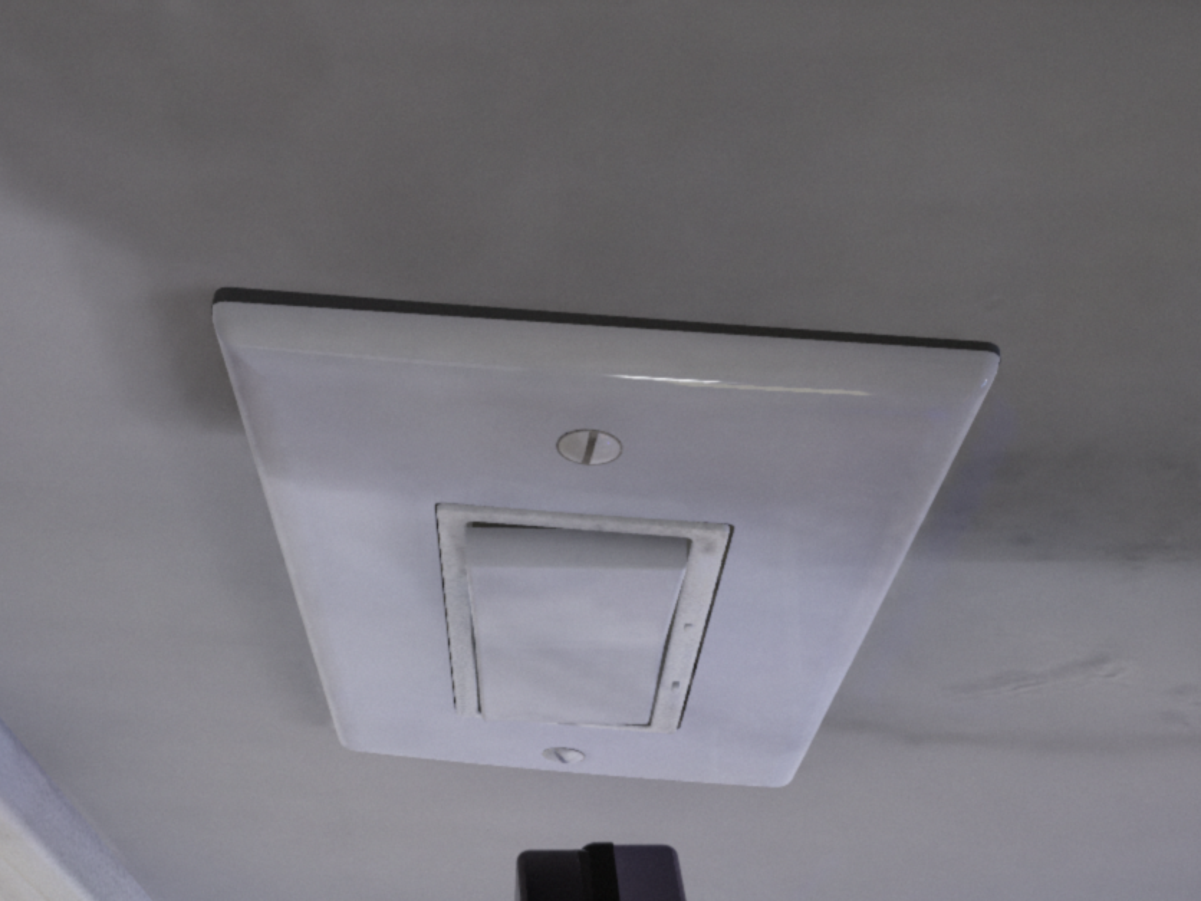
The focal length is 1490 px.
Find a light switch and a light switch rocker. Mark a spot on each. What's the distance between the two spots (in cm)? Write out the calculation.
Light switch: at (848, 474), depth ≈ 15.9 cm
Light switch rocker: at (583, 632), depth ≈ 19.6 cm
Difference in the image plane ≈ 3.2 cm
Depth difference = 19.6 − 15.9 = 3.7 cm
Distance = √(difference in the image plane² + depth difference²) = √(3.2² + 3.7²) = 4.9 cm
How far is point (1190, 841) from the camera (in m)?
0.27
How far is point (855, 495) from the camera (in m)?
0.16
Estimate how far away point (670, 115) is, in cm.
12.5
